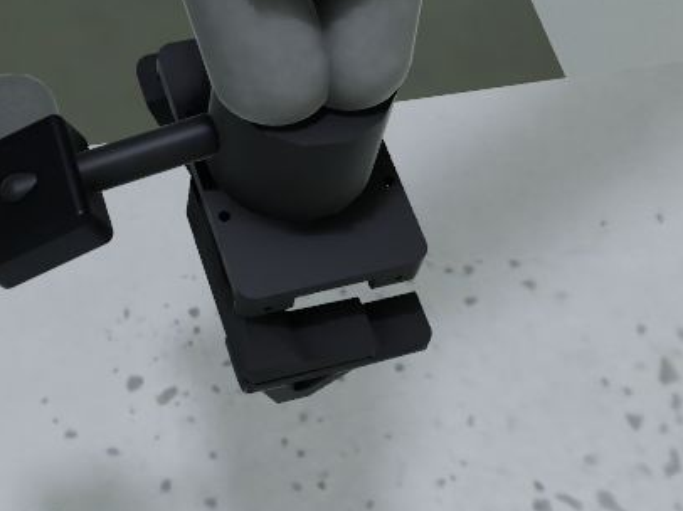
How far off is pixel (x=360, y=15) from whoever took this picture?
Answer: 43.2 cm
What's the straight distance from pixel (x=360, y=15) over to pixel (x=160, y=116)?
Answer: 13.2 cm
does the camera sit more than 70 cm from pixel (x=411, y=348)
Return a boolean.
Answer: false
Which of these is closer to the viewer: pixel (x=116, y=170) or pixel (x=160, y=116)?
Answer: pixel (x=116, y=170)
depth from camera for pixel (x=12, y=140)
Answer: 46.6 cm
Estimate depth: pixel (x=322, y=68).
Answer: 43.4 cm
